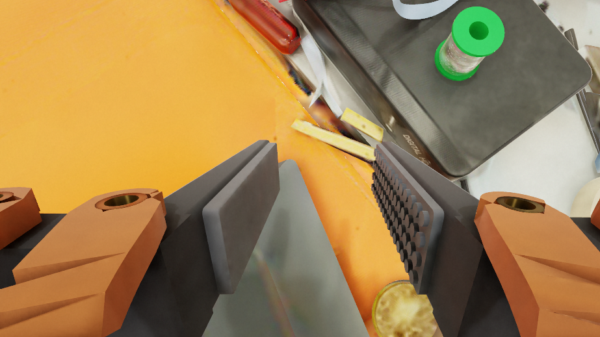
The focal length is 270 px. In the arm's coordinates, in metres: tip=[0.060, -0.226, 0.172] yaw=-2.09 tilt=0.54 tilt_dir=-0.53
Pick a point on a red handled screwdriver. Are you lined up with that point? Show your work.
Red handled screwdriver: at (255, 7)
Where the gripper would land: (325, 203)
Gap right in the picture ≈ -0.058 m
Gap up in the picture ≈ 0.162 m
Picture right, in the arm's axes = (cos(yaw), sin(yaw)) = (cos(-2.09), sin(-2.09)) = (-0.496, -0.868)
Picture up, in the arm's axes = (-sin(yaw), cos(yaw)) = (0.868, -0.496)
Move = gap right × picture right + gap up × picture up = -0.058 × (-0.496, -0.868) + 0.162 × (0.868, -0.496) = (0.169, -0.030) m
New position = tip + move = (0.060, -0.226) + (0.169, -0.030) = (0.229, -0.256) m
Distance to move = √(0.169² + (-0.030)²) = 0.172 m
Lined up (within 0.02 m)? 0.172 ≥ 0.02, so no
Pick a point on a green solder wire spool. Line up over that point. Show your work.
Green solder wire spool: at (465, 38)
Where the gripper would land: (325, 203)
Gap right in the picture ≈ 0.089 m
Gap up in the picture ≈ 0.099 m
Picture right, in the arm's axes = (cos(yaw), sin(yaw)) = (cos(-2.09), sin(-2.09)) = (-0.496, -0.868)
Picture up, in the arm's axes = (-sin(yaw), cos(yaw)) = (0.868, -0.496)
Move = gap right × picture right + gap up × picture up = 0.089 × (-0.496, -0.868) + 0.099 × (0.868, -0.496) = (0.042, -0.126) m
New position = tip + move = (0.060, -0.226) + (0.042, -0.126) = (0.102, -0.352) m
Distance to move = √(0.042² + (-0.126)²) = 0.133 m
Lined up to begin with (within 0.02 m)? 0.133 ≥ 0.02, so no
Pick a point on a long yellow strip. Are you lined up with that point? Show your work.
Long yellow strip: at (362, 154)
Where the gripper would land: (325, 203)
Gap right in the picture ≈ 0.031 m
Gap up in the picture ≈ 0.042 m
Picture right, in the arm's axes = (cos(yaw), sin(yaw)) = (cos(-2.09), sin(-2.09)) = (-0.496, -0.868)
Picture up, in the arm's axes = (-sin(yaw), cos(yaw)) = (0.868, -0.496)
Move = gap right × picture right + gap up × picture up = 0.031 × (-0.496, -0.868) + 0.042 × (0.868, -0.496) = (0.021, -0.048) m
New position = tip + move = (0.060, -0.226) + (0.021, -0.048) = (0.081, -0.274) m
Distance to move = √(0.021² + (-0.048)²) = 0.052 m
Lined up (within 0.02 m)? 0.052 ≥ 0.02, so no
